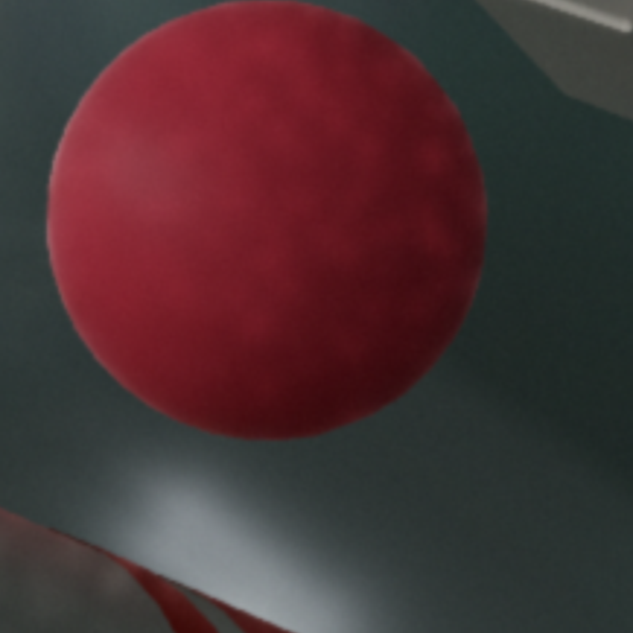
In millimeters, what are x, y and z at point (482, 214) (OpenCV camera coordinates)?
(20, -12, 196)

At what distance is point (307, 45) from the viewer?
7.25 inches

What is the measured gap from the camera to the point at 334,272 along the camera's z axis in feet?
0.585

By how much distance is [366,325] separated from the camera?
18.2cm

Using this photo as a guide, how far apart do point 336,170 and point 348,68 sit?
1.3 cm

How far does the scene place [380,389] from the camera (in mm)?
191

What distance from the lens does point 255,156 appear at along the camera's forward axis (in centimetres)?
17.6

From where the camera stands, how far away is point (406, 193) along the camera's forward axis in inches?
7.14

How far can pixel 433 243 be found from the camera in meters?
0.184

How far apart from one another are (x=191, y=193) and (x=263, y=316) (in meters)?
0.015

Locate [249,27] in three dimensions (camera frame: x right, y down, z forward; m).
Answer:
(-0.008, -0.033, 0.186)

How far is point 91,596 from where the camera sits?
133 millimetres

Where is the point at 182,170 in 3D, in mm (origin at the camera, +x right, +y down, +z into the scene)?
(-14, -16, 178)

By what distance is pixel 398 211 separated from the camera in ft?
0.592

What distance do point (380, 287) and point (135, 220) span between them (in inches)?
1.09
